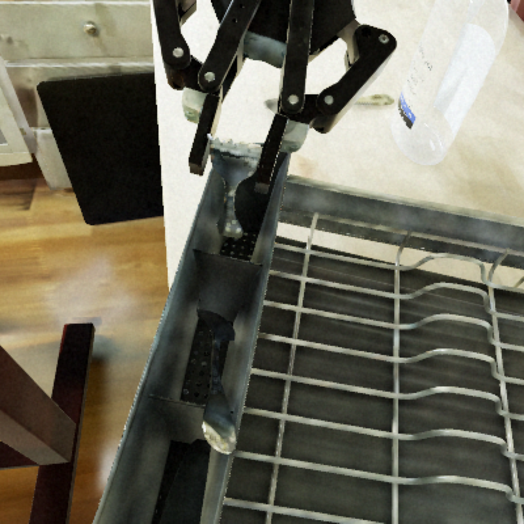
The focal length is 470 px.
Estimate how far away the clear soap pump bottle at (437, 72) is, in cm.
54.6
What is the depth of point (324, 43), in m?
0.25
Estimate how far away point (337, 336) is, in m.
0.40
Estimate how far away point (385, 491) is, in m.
0.33
